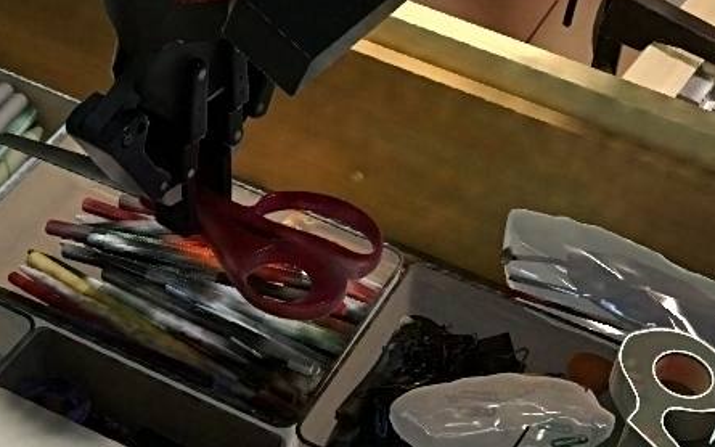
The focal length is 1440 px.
What's the camera depth reading for the red-handled scissors located at column 240, row 241, in centimetres? Return JSON. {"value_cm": 67.6}
What's the camera depth reading for the tape dispenser located at column 678, row 404, in centimetres? Return JSON. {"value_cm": 73.0}
What's the camera depth reading for the dark pen located at column 259, row 348, in centimetres? Return JSON. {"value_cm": 79.1}
What's the camera depth reading for point column 265, row 338, in centimetres? Return JSON. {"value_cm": 79.3}
What's the camera depth reading for point column 690, row 184, in centimetres? Return JSON. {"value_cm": 78.4}
What's the camera depth reading for point column 187, row 53, in centimetres? Return JSON. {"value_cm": 61.4}
Distance from camera: which is greater, point column 304, row 4 or point column 147, row 243? Return JSON. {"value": "point column 147, row 243"}
Estimate the distance from the camera to point column 612, row 158. Answer in centimetres. Return JSON. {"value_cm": 79.8}
